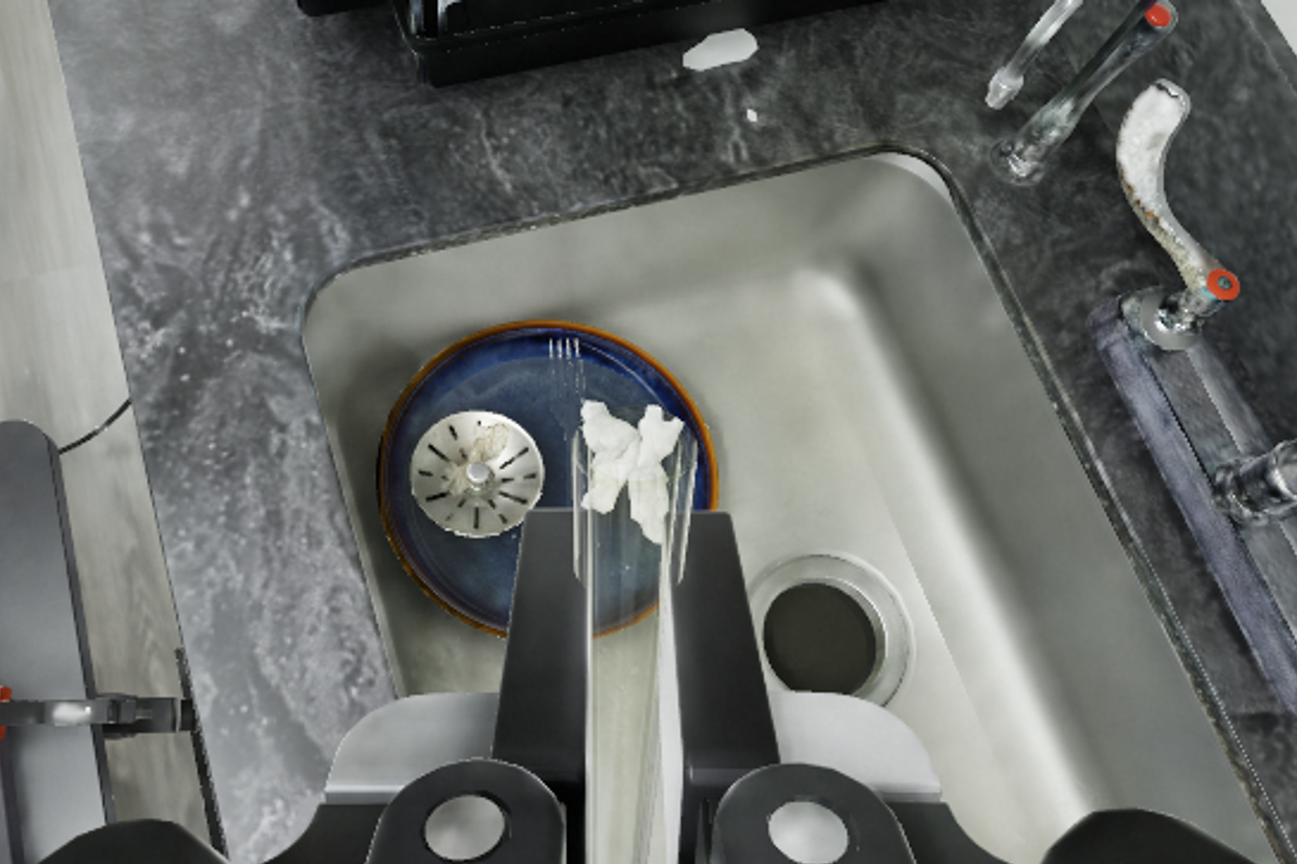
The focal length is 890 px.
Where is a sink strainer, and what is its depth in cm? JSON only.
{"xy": [486, 451], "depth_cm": 57.7}
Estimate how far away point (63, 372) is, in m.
1.343
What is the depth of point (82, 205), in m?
1.428
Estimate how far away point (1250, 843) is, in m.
0.463
